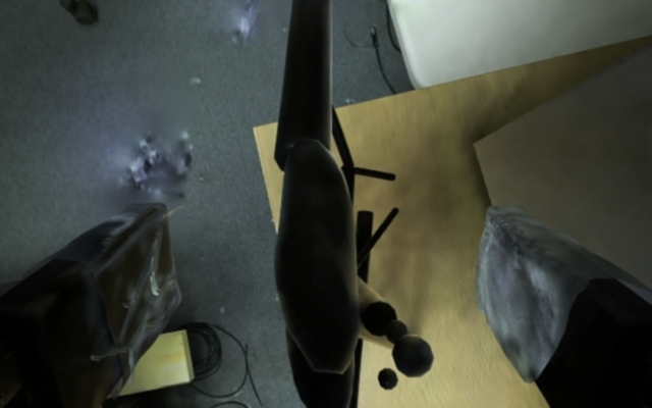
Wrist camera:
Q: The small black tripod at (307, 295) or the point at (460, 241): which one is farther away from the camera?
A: point at (460, 241)
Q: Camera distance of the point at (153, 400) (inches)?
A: 43.4
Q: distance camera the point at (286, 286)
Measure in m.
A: 0.071
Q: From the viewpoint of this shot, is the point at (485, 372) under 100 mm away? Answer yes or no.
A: no
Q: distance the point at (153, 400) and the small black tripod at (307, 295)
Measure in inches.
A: 49.8
